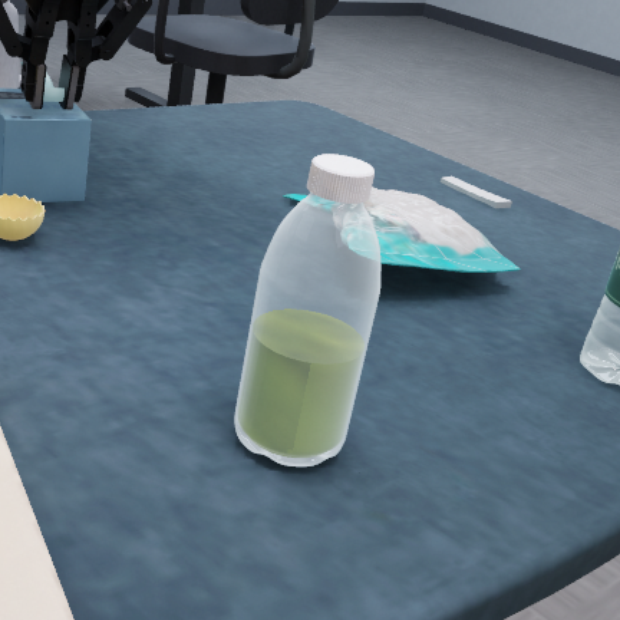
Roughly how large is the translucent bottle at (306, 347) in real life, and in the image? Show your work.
Physical span ≈ 13.8 cm
Opposite edges: (283, 464), (335, 202)
Span in pixels = √((335 − 283)² + (464 − 202)²) = 267 px
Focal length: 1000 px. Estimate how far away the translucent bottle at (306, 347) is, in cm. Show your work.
Depth = focal length × physical span ÷ span in pixels = 1000 × 13.8 ÷ 267 = 51.7 cm
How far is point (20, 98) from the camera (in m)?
0.809
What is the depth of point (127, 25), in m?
0.751
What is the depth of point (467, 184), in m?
1.006
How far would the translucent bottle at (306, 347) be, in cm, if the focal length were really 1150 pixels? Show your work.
Depth = focal length × physical span ÷ span in pixels = 1150 × 13.8 ÷ 267 = 59.4 cm
